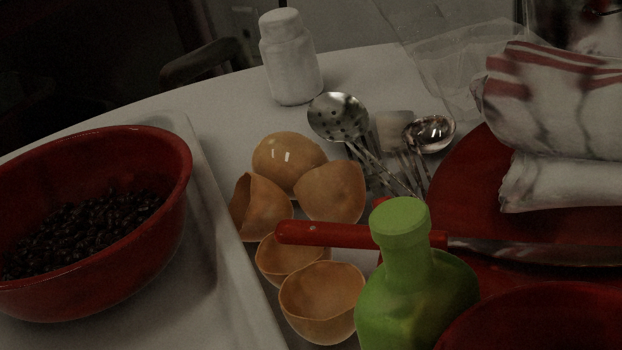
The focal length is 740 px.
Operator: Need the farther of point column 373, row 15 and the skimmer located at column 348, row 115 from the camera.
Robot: point column 373, row 15
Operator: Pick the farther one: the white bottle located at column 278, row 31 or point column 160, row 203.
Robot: the white bottle located at column 278, row 31
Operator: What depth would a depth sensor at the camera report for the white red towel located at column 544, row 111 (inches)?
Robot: around 15.0 inches
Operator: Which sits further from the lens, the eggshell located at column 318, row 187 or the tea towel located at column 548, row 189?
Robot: the eggshell
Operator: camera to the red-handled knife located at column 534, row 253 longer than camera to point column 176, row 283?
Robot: no
